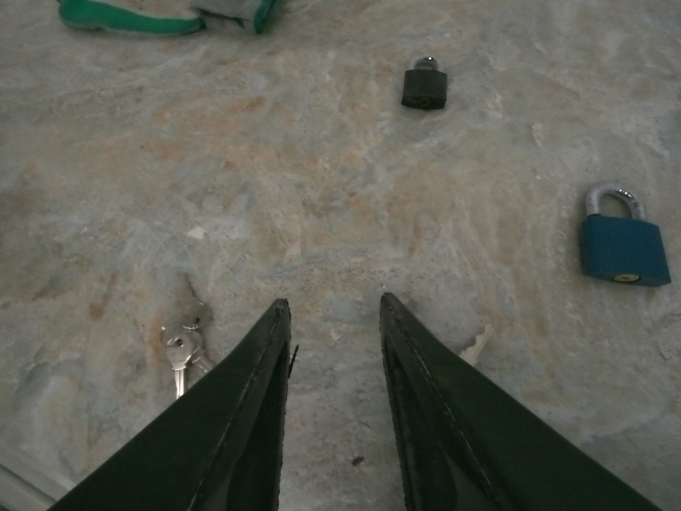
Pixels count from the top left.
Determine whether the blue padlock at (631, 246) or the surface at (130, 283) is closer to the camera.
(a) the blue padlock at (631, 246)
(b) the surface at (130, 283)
a
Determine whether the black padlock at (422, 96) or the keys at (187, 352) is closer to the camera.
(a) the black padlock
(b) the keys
b
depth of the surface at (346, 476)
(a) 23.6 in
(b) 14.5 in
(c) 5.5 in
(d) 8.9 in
c
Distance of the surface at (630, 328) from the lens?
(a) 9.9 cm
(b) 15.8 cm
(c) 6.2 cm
b
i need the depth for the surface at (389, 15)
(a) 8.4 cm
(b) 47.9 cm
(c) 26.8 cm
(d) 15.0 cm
c
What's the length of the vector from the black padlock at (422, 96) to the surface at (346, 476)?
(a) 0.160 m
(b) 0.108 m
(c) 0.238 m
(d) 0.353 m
c
